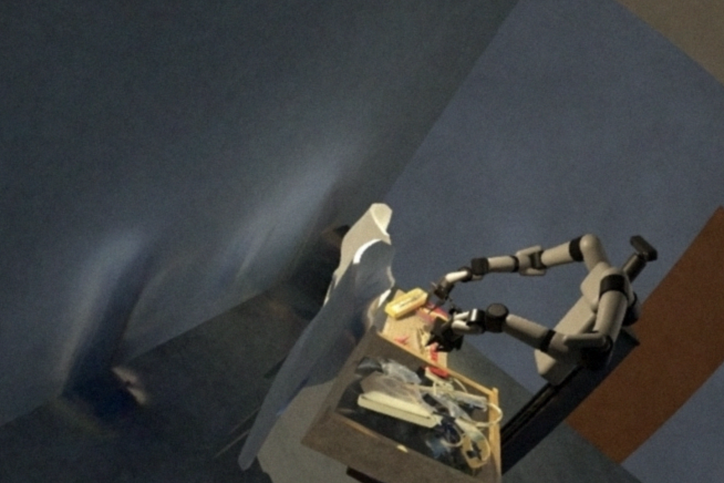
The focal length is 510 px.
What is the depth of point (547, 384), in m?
1.678
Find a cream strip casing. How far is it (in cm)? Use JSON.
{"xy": [410, 414], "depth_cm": 109.9}
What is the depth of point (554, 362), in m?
1.530
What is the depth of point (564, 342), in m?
1.171
